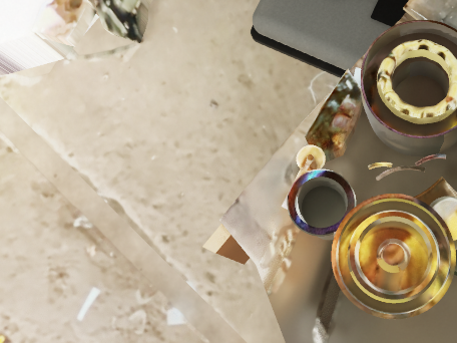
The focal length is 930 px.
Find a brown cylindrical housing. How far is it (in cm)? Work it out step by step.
Location: (416, 103)
Edges: (362, 61), (452, 145)
Span in the image = sqrt((452 - 362)^2 + (145 - 61)^2) = 123 px
Physical span: about 19.9 cm
Depth = focal length * physical span / span in the image = 930 * 19.9 / 123 = 150.5 cm
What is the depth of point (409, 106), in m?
1.404
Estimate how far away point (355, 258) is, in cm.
120.3
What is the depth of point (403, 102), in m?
1.412
